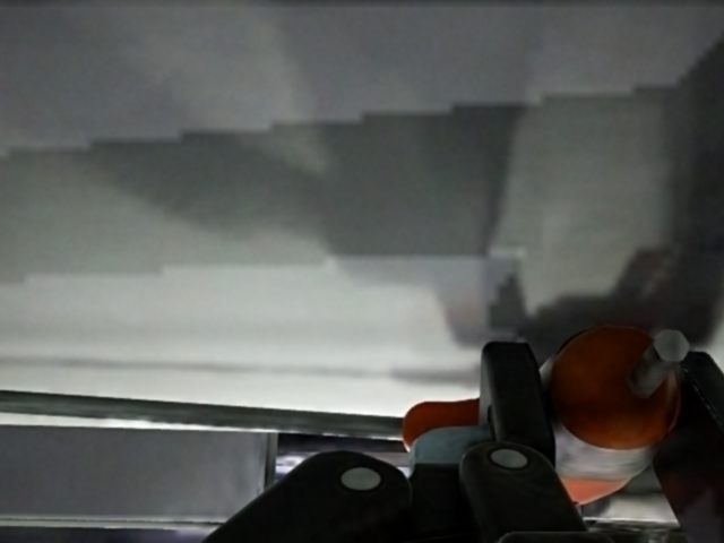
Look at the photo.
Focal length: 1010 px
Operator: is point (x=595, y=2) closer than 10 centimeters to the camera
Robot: Yes.
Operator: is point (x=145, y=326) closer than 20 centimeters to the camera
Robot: Yes.
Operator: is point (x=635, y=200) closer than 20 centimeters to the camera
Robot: Yes.
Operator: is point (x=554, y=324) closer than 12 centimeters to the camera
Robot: No.
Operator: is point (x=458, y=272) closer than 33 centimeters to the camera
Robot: Yes.
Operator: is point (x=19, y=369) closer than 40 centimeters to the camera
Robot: Yes.
